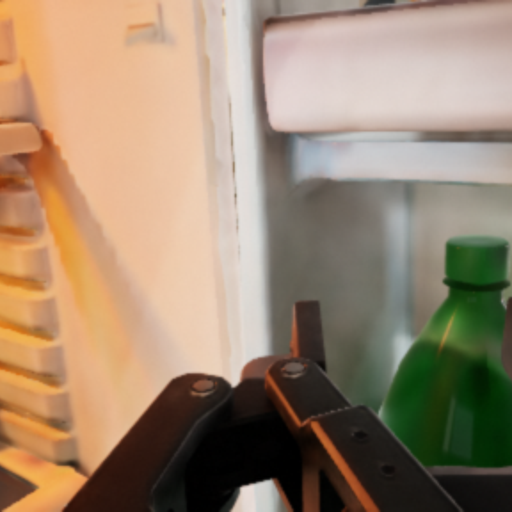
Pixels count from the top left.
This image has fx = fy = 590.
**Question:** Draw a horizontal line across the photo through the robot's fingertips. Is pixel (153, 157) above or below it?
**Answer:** above

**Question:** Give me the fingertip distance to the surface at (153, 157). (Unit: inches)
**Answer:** 11.3

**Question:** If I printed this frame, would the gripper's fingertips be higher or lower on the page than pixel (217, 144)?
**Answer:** lower

